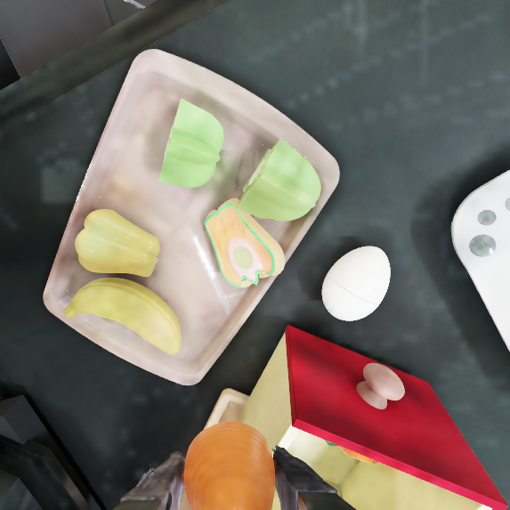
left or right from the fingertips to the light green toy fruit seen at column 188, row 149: Left.
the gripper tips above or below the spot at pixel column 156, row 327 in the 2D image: Below.
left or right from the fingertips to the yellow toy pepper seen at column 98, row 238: Left.
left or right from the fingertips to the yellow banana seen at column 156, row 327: Left.
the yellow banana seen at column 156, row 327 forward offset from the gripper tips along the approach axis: 11.4 centimeters.
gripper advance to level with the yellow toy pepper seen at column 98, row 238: 11.5 centimeters.
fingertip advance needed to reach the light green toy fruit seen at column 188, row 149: 7.9 centimeters.
